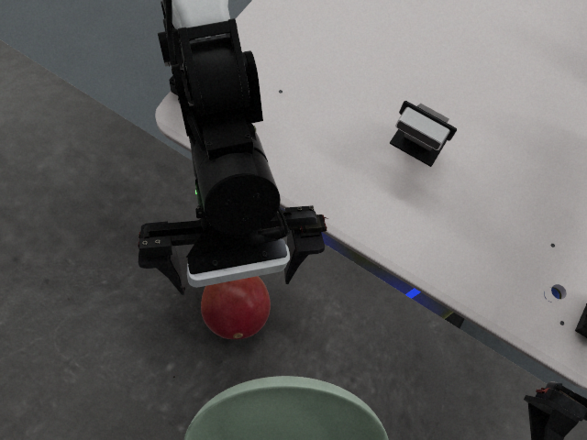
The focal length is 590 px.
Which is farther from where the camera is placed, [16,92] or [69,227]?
[16,92]

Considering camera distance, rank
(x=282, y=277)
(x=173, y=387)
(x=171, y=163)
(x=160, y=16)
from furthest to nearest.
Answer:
(x=160, y=16) > (x=171, y=163) > (x=282, y=277) > (x=173, y=387)

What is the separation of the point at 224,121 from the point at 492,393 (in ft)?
1.479

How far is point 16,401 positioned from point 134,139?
1.139 feet

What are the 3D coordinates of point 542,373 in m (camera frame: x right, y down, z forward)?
(0.615, 0.379, 1.466)

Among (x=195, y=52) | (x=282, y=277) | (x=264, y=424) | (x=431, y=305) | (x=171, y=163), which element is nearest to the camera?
(x=195, y=52)

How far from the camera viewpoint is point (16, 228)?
0.726 metres

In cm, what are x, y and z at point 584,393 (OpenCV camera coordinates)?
(71.3, 42.5, 145.4)

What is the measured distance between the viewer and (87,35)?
1774mm

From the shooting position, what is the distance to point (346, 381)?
0.682 m

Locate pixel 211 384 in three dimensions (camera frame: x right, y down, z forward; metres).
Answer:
(-0.092, 0.185, 0.669)

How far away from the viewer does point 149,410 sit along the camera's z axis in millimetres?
653

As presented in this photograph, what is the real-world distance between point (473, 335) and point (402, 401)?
0.882 m

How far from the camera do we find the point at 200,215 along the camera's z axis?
553 millimetres

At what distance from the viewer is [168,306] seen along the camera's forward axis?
0.701 meters

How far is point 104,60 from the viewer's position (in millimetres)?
1742

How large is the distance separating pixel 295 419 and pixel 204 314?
155 millimetres

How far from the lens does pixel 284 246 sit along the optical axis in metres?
0.515

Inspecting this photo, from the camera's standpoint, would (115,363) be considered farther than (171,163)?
No

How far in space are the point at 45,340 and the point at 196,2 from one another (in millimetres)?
432

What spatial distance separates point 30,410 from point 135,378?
113mm

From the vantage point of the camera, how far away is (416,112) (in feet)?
2.324

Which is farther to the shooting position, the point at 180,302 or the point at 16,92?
the point at 16,92
